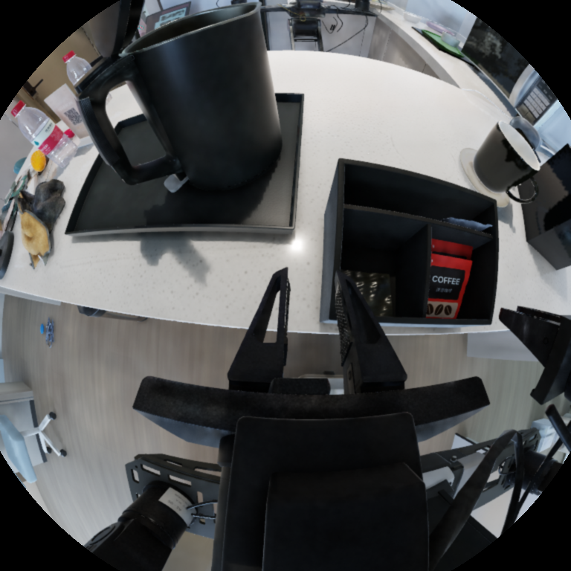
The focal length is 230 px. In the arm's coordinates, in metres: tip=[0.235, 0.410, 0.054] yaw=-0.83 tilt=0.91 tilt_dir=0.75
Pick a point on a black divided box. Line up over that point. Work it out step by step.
Black divided box: pixel (375, 231)
Spot straight below the gripper: (302, 299)
Gap right in the picture ~ 0.060 m
Gap up in the picture ~ 0.054 m
Picture right, in the arm's axes = (cos(yaw), sin(yaw)) = (cos(-0.83), sin(-0.83)) = (0.675, -0.738)
Picture up, in the arm's axes = (-sin(yaw), cos(yaw)) = (0.738, 0.675)
Move = gap right * picture right + gap up * picture up = 0.060 * (0.675, -0.738) + 0.054 * (0.738, 0.675) = (0.080, -0.008) m
New position = tip + move = (0.235, 0.410) + (0.080, -0.008) = (0.315, 0.402) m
Length of the move = sqrt(0.080**2 + (-0.008)**2) = 0.080 m
Lined up before moving (within 0.02 m)? 0.080 >= 0.02, so no
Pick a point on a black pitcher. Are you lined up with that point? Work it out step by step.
Black pitcher: pixel (225, 99)
Spot straight below the gripper: (302, 299)
Gap right in the picture ~ -0.063 m
Gap up in the picture ~ 0.133 m
Picture right, in the arm's axes = (cos(yaw), sin(yaw)) = (cos(-0.83), sin(-0.83)) = (0.675, -0.738)
Picture up, in the arm's axes = (-sin(yaw), cos(yaw)) = (0.738, 0.675)
Move = gap right * picture right + gap up * picture up = -0.063 * (0.675, -0.738) + 0.133 * (0.738, 0.675) = (0.056, 0.136) m
New position = tip + move = (0.235, 0.410) + (0.056, 0.136) = (0.291, 0.546) m
Length of the move = sqrt(0.056**2 + 0.136**2) = 0.147 m
Lined up (within 0.02 m)? 0.147 >= 0.02, so no
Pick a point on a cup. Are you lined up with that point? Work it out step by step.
Cup: pixel (497, 152)
Spot straight below the gripper: (302, 299)
Gap right in the picture ~ 0.261 m
Gap up in the picture ~ 0.187 m
Picture right, in the arm's axes = (cos(yaw), sin(yaw)) = (cos(-0.83), sin(-0.83)) = (0.675, -0.738)
Picture up, in the arm's axes = (-sin(yaw), cos(yaw)) = (0.738, 0.675)
Move = gap right * picture right + gap up * picture up = 0.261 * (0.675, -0.738) + 0.187 * (0.738, 0.675) = (0.314, -0.066) m
New position = tip + move = (0.235, 0.410) + (0.314, -0.066) = (0.549, 0.344) m
Length of the move = sqrt(0.314**2 + (-0.066)**2) = 0.321 m
Lined up (within 0.02 m)? 0.321 >= 0.02, so no
